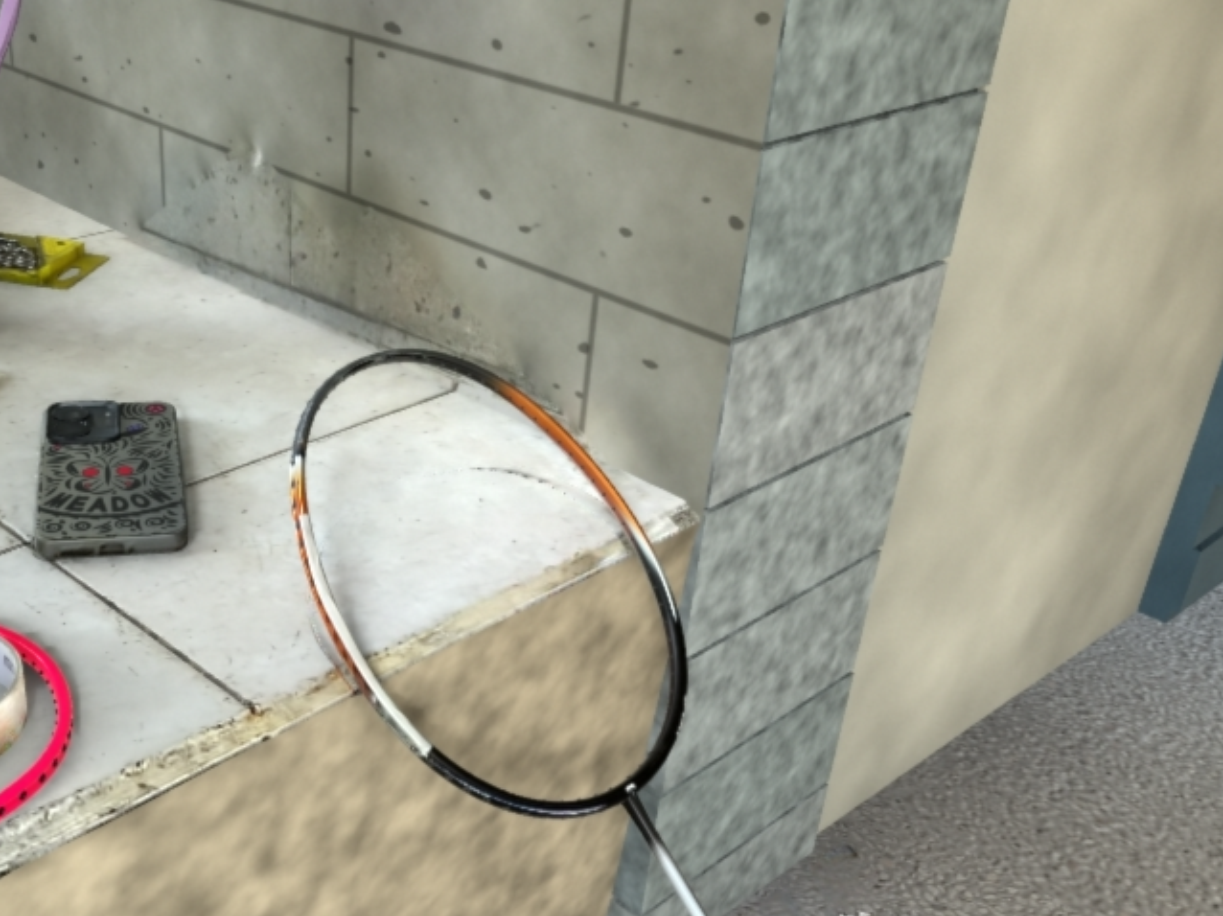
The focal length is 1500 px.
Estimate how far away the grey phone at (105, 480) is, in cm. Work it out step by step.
Real span ~ 7.6 cm
Opposite edges: (38, 480), (184, 480)
Apparent span = 184 - 38 = 146 px
Distance from the camera = focal length * real span / apparent span = 1500 * 7.6 / 146 = 78.1 cm
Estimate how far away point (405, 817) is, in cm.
76.1
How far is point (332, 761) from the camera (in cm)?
69.2
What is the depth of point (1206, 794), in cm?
124.1
